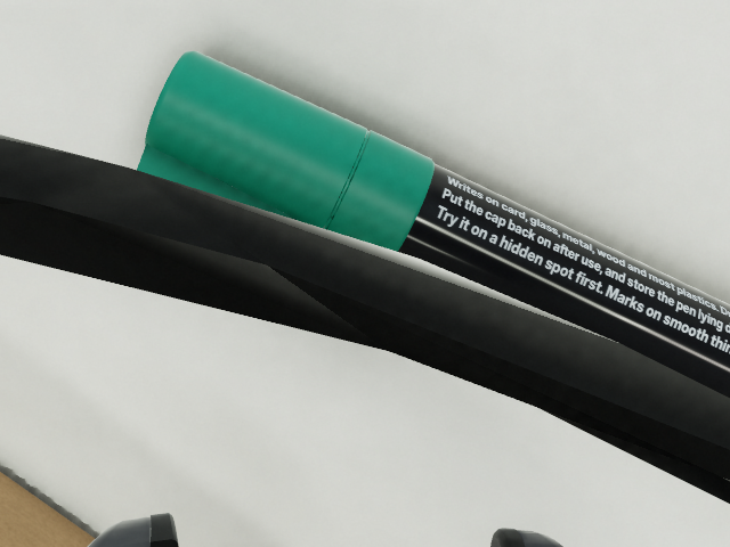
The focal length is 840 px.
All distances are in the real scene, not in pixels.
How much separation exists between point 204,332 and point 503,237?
0.192ft

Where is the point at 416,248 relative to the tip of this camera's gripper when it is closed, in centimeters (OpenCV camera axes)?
(0.5, -3.6, 2.2)

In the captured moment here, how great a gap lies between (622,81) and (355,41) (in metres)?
0.042

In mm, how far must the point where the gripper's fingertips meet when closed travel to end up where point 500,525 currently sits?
69

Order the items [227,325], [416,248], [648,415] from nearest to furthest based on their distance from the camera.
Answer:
1. [648,415]
2. [416,248]
3. [227,325]

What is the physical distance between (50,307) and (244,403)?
0.127 ft

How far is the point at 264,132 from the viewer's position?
0.118 metres

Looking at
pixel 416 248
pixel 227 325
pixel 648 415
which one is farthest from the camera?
pixel 227 325

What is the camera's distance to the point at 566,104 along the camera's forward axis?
0.131m

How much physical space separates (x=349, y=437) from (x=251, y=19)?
0.077 metres

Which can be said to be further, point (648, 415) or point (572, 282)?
point (572, 282)

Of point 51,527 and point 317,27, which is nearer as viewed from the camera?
point 317,27

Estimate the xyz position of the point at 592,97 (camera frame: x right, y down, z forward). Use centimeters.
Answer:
(3.5, -2.7, 13.1)

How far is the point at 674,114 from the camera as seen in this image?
0.131 metres

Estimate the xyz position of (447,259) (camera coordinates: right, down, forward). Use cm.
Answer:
(1.2, -0.2, 12.4)

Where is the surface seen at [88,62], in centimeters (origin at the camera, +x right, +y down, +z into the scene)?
(-4.4, -3.3, 13.3)

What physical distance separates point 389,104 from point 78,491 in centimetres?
9.8

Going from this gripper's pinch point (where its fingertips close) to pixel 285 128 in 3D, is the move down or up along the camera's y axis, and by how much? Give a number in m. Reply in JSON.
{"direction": "up", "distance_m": 0.053}

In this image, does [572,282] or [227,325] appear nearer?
[572,282]

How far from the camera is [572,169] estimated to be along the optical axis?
0.444 feet

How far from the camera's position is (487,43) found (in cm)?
12.8

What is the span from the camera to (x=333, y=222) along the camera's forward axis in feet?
0.403

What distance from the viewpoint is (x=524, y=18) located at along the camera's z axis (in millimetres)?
127

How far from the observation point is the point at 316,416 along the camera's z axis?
0.514ft

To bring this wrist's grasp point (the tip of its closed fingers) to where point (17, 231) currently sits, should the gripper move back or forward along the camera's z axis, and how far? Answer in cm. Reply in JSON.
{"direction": "back", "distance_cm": 6.4}

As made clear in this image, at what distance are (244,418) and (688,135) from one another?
0.092 meters

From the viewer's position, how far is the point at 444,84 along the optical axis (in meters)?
0.131
